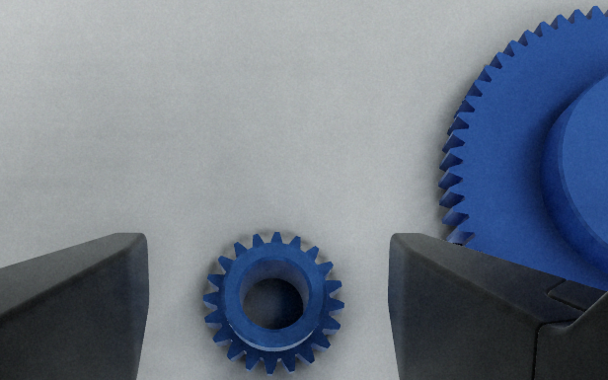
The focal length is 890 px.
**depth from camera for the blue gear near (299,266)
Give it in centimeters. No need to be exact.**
13 cm.

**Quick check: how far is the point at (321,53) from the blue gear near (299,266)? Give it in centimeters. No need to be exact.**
The distance is about 5 cm.

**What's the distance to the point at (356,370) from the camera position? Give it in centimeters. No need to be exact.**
About 15 cm from the camera.

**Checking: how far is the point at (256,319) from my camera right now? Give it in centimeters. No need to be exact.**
The depth is 15 cm.

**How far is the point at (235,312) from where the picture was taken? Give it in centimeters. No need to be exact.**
About 13 cm.

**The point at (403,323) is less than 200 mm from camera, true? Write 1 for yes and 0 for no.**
1

